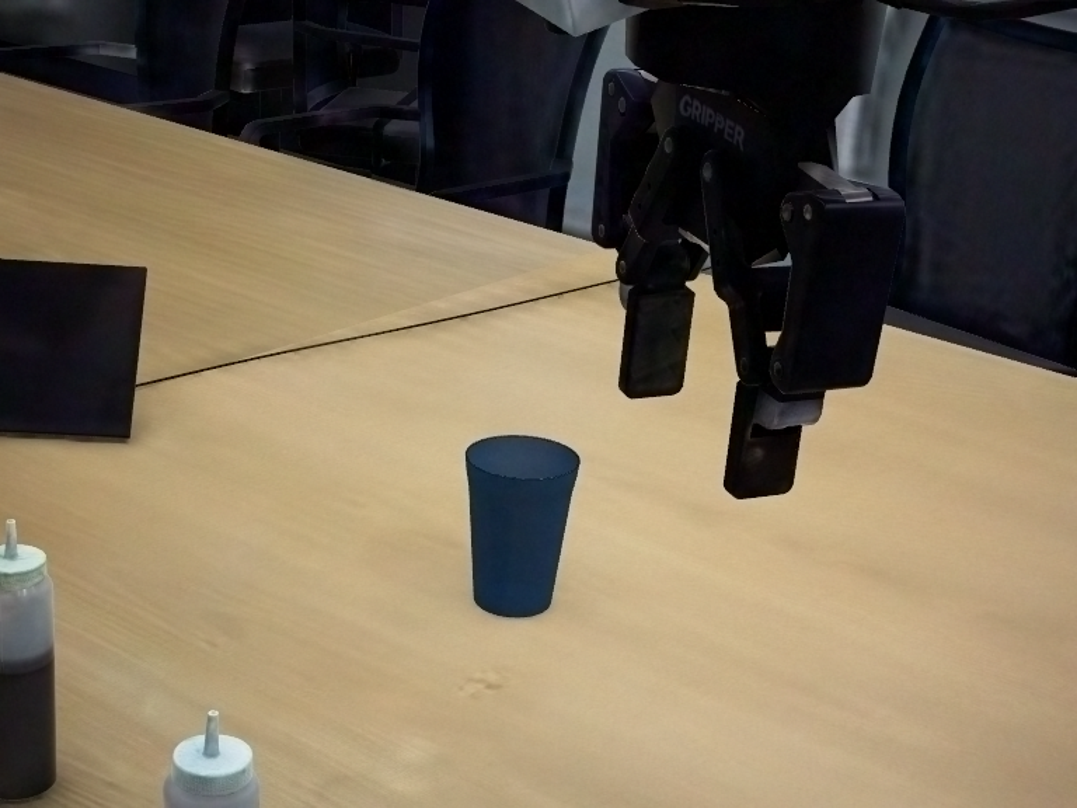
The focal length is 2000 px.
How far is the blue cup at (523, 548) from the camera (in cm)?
151.6
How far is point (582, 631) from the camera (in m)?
1.482
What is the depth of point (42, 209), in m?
2.416
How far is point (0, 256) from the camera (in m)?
2.234
